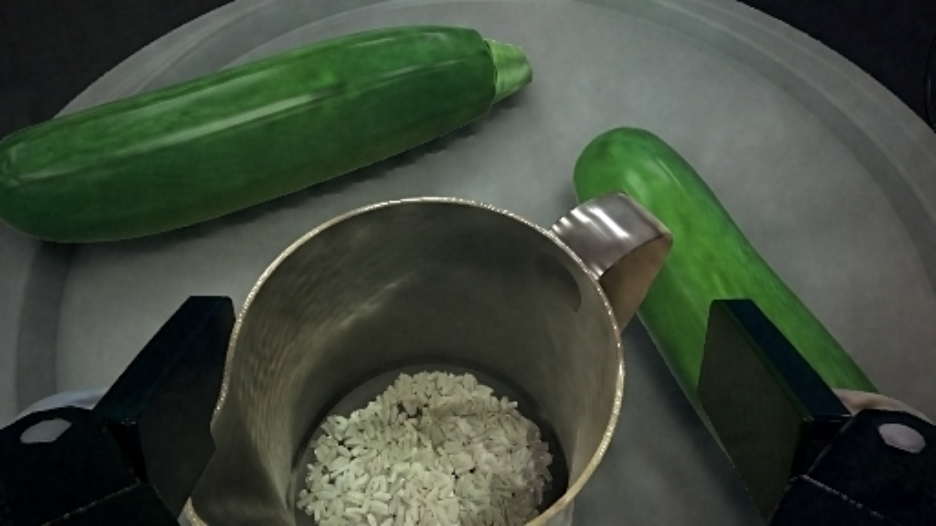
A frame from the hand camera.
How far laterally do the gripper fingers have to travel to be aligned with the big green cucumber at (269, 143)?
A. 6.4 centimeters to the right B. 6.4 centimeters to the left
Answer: B. 6.4 centimeters to the left
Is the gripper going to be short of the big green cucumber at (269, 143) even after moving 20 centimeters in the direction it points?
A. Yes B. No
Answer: B. No
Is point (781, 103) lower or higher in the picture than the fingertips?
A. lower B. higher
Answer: B. higher
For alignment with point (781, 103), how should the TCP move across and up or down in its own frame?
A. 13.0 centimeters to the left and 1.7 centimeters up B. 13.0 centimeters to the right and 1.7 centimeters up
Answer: B. 13.0 centimeters to the right and 1.7 centimeters up
